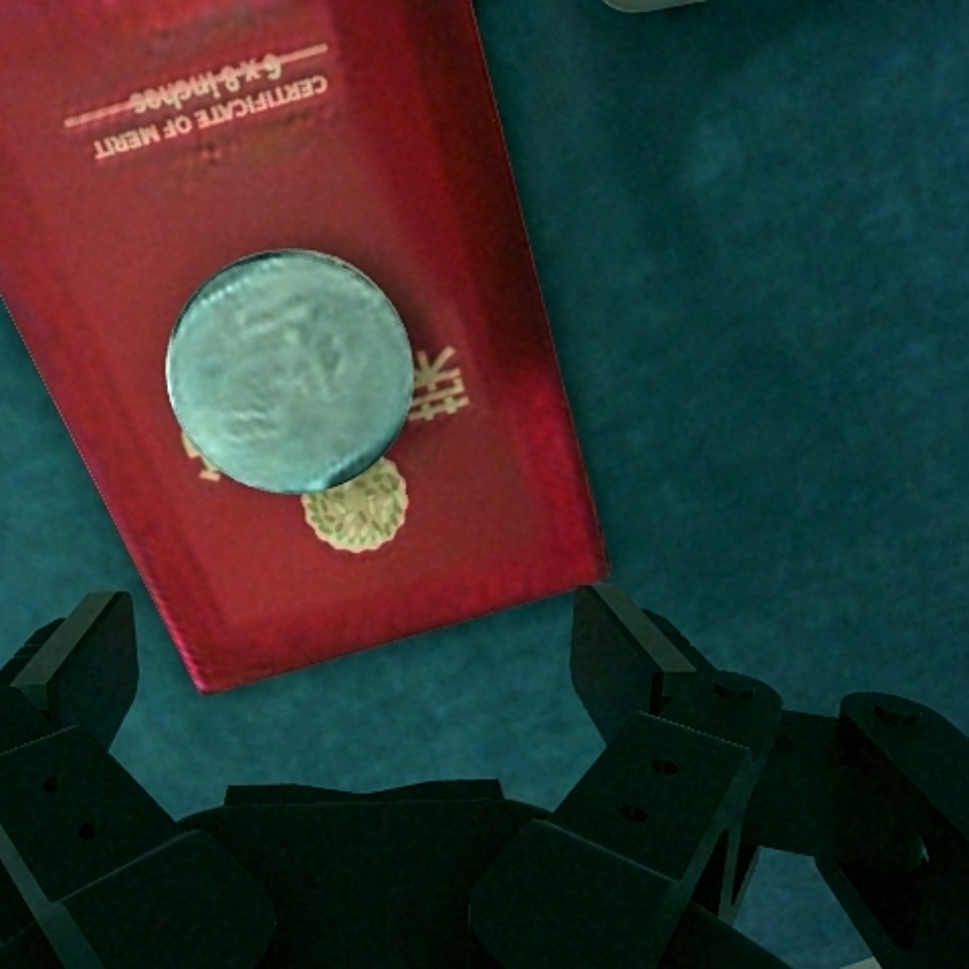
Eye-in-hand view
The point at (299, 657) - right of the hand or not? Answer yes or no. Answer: no
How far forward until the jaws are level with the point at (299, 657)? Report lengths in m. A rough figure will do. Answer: 0.11 m
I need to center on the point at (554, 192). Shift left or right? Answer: right
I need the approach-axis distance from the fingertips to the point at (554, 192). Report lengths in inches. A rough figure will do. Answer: 4 in
